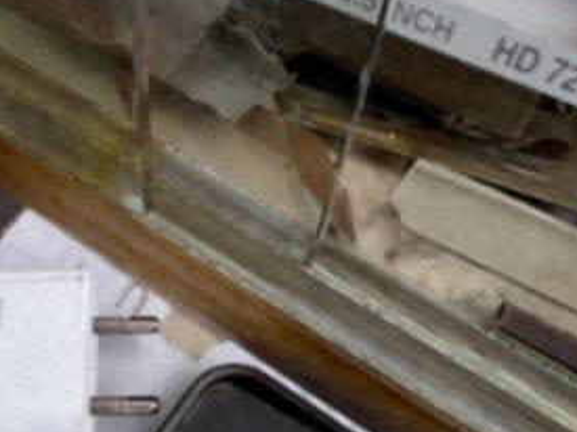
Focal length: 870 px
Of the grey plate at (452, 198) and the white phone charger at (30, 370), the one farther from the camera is the grey plate.
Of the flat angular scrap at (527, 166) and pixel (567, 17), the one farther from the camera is the flat angular scrap at (527, 166).
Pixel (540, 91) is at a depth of 18.5 centimeters.
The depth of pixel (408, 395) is 19.1 centimeters.
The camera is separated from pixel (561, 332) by 19.8 centimeters.
